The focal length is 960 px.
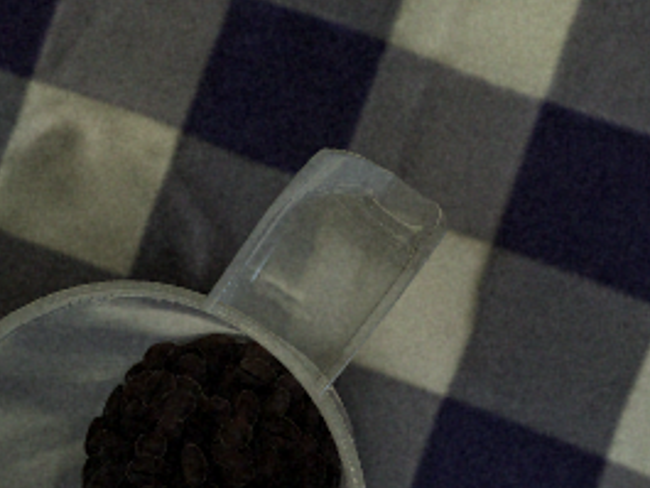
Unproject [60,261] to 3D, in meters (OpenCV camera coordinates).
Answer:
(-0.069, 0.004, 0.255)

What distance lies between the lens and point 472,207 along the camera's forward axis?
0.24 meters

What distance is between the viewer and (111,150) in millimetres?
255

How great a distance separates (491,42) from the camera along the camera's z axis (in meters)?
0.25

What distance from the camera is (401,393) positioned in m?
0.24

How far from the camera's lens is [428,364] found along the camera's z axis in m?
0.24

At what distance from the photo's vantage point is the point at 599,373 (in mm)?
238

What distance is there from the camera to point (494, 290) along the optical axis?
0.794ft

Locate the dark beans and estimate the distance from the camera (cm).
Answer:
[202, 481], 21.5 cm

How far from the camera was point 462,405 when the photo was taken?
0.790 ft

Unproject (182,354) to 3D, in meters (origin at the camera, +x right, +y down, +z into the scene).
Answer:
(-0.034, 0.027, 0.235)
